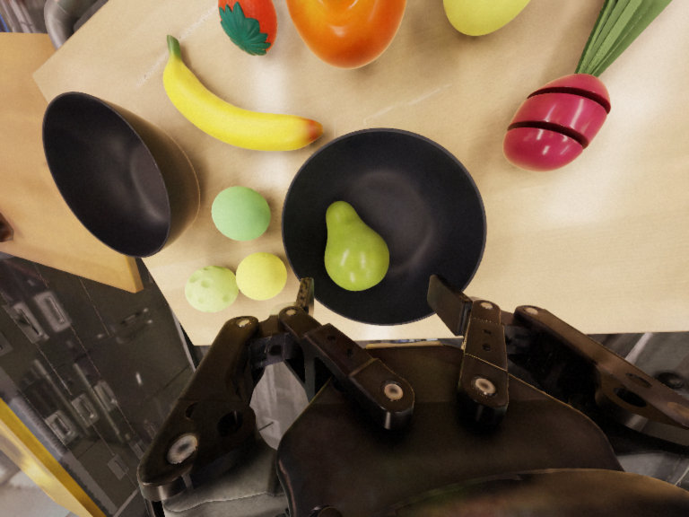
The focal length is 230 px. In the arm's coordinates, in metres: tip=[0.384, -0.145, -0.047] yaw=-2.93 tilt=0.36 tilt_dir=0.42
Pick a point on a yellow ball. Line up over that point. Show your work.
Yellow ball: at (263, 275)
Where the gripper would land: (377, 257)
Error right in the picture ≈ -0.128 m
Error up in the picture ≈ -0.042 m
Picture right, in the arm's axes = (cos(yaw), sin(yaw)) = (cos(-2.93), sin(-2.93)) = (-0.978, -0.210)
Picture up, in the arm's axes = (-sin(yaw), cos(yaw)) = (0.210, -0.978)
Move = error right * picture right + error up * picture up = -0.128 * (-0.978, -0.210) + (-0.042) * (0.210, -0.978) = (0.116, 0.068) m
New position = tip + move = (0.384, -0.145) + (0.116, 0.068) = (0.500, -0.077) m
Distance to move = sqrt(0.116^2 + 0.068^2) = 0.134 m
Already lined up (within 0.02 m)? 0.134 >= 0.02, so no
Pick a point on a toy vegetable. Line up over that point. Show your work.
Toy vegetable: at (608, 43)
Where the gripper would land: (377, 257)
Error right in the picture ≈ 0.130 m
Error up in the picture ≈ 0.152 m
Picture right, in the arm's axes = (cos(yaw), sin(yaw)) = (cos(-2.93), sin(-2.93)) = (-0.978, -0.210)
Picture up, in the arm's axes = (-sin(yaw), cos(yaw)) = (0.210, -0.978)
Move = error right * picture right + error up * picture up = 0.130 * (-0.978, -0.210) + 0.152 * (0.210, -0.978) = (-0.095, -0.176) m
New position = tip + move = (0.384, -0.145) + (-0.095, -0.176) = (0.289, -0.321) m
Distance to move = sqrt((-0.095)^2 + (-0.176)^2) = 0.200 m
Already lined up (within 0.02 m)? 0.200 >= 0.02, so no
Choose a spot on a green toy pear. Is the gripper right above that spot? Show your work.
Green toy pear: at (370, 253)
Where the gripper would land: (377, 257)
Error right in the picture ≈ -0.007 m
Error up in the picture ≈ 0.005 m
Picture right, in the arm's axes = (cos(yaw), sin(yaw)) = (cos(-2.93), sin(-2.93)) = (-0.978, -0.210)
Picture up, in the arm's axes = (-sin(yaw), cos(yaw)) = (0.210, -0.978)
Move = error right * picture right + error up * picture up = -0.007 * (-0.978, -0.210) + 0.005 * (0.210, -0.978) = (0.008, -0.003) m
New position = tip + move = (0.384, -0.145) + (0.008, -0.003) = (0.392, -0.148) m
Distance to move = sqrt(0.008^2 + (-0.003)^2) = 0.009 m
Lined up (within 0.02 m)? 0.009 < 0.02, so yes
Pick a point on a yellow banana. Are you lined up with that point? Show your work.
Yellow banana: at (248, 129)
Where the gripper would land: (377, 257)
Error right in the picture ≈ -0.132 m
Error up in the picture ≈ 0.104 m
Picture right, in the arm's axes = (cos(yaw), sin(yaw)) = (cos(-2.93), sin(-2.93)) = (-0.978, -0.210)
Picture up, in the arm's axes = (-sin(yaw), cos(yaw)) = (0.210, -0.978)
Move = error right * picture right + error up * picture up = -0.132 * (-0.978, -0.210) + 0.104 * (0.210, -0.978) = (0.151, -0.074) m
New position = tip + move = (0.384, -0.145) + (0.151, -0.074) = (0.535, -0.219) m
Distance to move = sqrt(0.151^2 + (-0.074)^2) = 0.168 m
Lined up (within 0.02 m)? 0.168 >= 0.02, so no
